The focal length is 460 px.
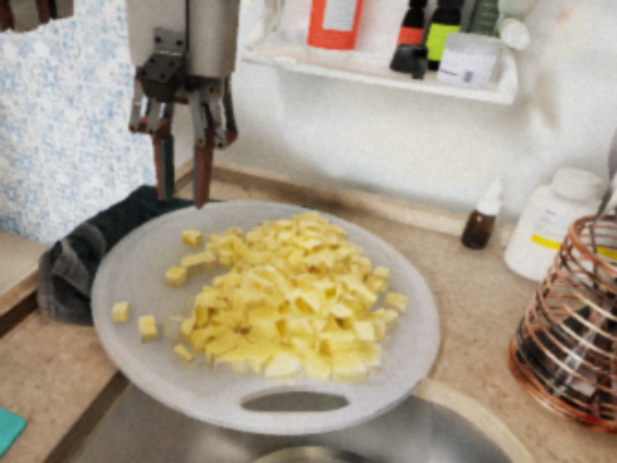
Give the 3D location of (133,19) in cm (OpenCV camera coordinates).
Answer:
(-13.8, -16.3, 35.1)

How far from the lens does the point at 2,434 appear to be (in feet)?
0.90

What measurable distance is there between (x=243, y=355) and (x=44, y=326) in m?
0.17

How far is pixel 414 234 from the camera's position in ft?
1.95

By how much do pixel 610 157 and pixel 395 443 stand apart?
0.29 meters

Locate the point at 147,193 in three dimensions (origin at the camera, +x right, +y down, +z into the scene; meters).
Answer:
(-0.196, -0.045, 0.536)

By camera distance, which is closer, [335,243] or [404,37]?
[335,243]

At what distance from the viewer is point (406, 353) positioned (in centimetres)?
39.6

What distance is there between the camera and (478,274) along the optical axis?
53.4 cm

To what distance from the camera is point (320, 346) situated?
36.6cm

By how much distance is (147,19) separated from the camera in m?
0.35

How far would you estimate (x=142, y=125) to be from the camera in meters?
0.40

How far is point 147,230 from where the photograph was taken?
49.0 cm

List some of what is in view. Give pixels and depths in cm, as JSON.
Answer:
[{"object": "dark grey towel", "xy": [59, 272], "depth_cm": 38.8}, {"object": "copper wire cutlery holder", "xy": [579, 386], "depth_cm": 39.4}]

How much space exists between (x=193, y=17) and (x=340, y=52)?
0.881 feet

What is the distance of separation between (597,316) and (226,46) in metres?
0.34

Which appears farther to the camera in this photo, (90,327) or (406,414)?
(406,414)

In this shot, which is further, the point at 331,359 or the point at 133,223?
the point at 133,223
